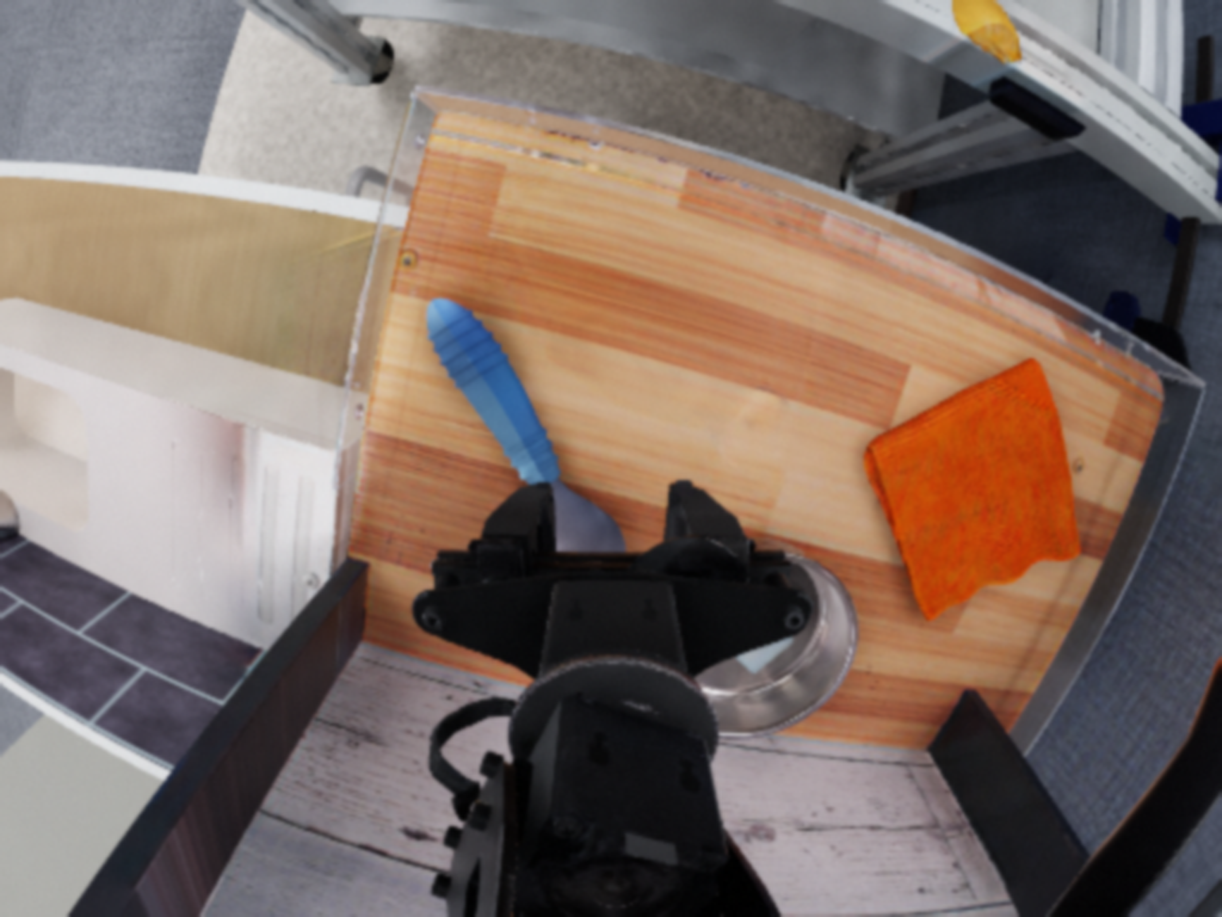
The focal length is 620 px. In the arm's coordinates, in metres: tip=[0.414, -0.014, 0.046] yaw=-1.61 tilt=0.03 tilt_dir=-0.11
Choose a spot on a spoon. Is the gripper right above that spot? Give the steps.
Spoon: at (535, 454)
Where the gripper would land: (611, 470)
Gap right in the picture ~ -0.030 m
Gap up in the picture ~ 0.010 m
Picture right, in the arm's axes = (cos(yaw), sin(yaw)) = (cos(-1.61), sin(-1.61)) = (-0.039, -0.999)
Picture up, in the arm's axes = (-sin(yaw), cos(yaw)) = (0.999, -0.039)
Move = gap right * picture right + gap up * picture up = -0.030 * (-0.039, -0.999) + 0.010 * (0.999, -0.039) = (0.011, 0.030) m
New position = tip + move = (0.414, -0.014) + (0.011, 0.030) = (0.425, 0.016) m
Distance to move = sqrt(0.011**2 + 0.030**2) = 0.032 m
Lined up (within 0.02 m)? 0.032 >= 0.02, so no
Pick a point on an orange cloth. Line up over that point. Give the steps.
Orange cloth: at (955, 490)
Where the gripper would land: (611, 470)
Gap right in the picture ~ 0.159 m
Gap up in the picture ~ -0.009 m
Picture right, in the arm's axes = (cos(yaw), sin(yaw)) = (cos(-1.61), sin(-1.61)) = (-0.039, -0.999)
Picture up, in the arm's axes = (-sin(yaw), cos(yaw)) = (0.999, -0.039)
Move = gap right * picture right + gap up * picture up = 0.159 * (-0.039, -0.999) + (-0.009) * (0.999, -0.039) = (-0.015, -0.158) m
New position = tip + move = (0.414, -0.014) + (-0.015, -0.158) = (0.399, -0.172) m
Distance to move = sqrt((-0.015)**2 + (-0.158)**2) = 0.159 m
Lined up before the move (within 0.02 m)? 0.159 >= 0.02, so no
